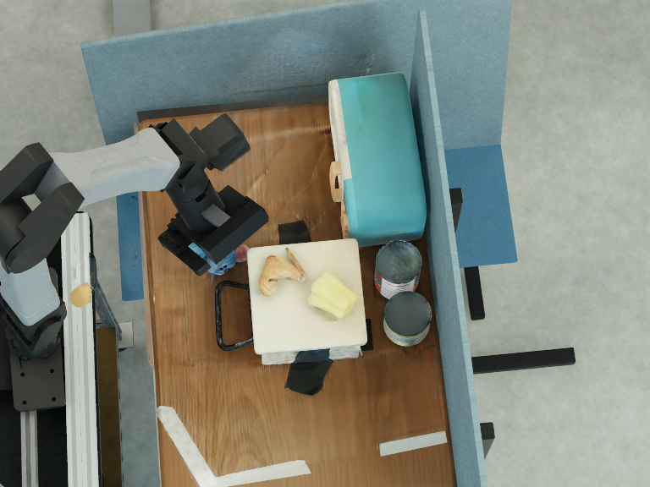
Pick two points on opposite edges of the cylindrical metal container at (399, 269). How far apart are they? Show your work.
Physical span ≈ 6.1 cm
Endpoints: (375, 267), (420, 272)
Span in the image = √((420 - 375)² + (272 - 267)²) = 45 px
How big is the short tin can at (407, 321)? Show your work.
Physical span ≈ 8.0 cm
Endpoints: (407, 290), (407, 346)
Span in the image = 346 - 290 = 56 px
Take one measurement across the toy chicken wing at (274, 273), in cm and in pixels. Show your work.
Physical span ≈ 6.2 cm
Endpoints: (258, 281), (299, 262)
Span in the image = √((299 - 258)² + (281 - 262)²) = 45 px
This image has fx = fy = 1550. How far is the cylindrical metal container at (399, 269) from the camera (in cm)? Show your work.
Distance from the camera = focal length · physical span / span in the image = 1550 · 6.1 / 45 = 210.1 cm
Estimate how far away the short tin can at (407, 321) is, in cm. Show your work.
Distance from the camera = focal length · physical span / span in the image = 1550 · 8.0 / 56 = 221.4 cm
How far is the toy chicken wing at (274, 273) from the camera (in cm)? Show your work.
Distance from the camera = focal length · physical span / span in the image = 1550 · 6.2 / 45 = 213.6 cm
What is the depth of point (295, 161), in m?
2.239
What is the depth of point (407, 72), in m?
2.292
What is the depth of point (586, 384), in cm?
280.3
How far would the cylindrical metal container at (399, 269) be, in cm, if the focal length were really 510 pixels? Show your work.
Distance from the camera = focal length · physical span / span in the image = 510 · 6.1 / 45 = 69.1 cm
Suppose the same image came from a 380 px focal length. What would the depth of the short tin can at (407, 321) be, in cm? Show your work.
Distance from the camera = focal length · physical span / span in the image = 380 · 8.0 / 56 = 54.3 cm
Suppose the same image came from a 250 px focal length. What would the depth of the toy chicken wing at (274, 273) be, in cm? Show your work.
Distance from the camera = focal length · physical span / span in the image = 250 · 6.2 / 45 = 34.4 cm
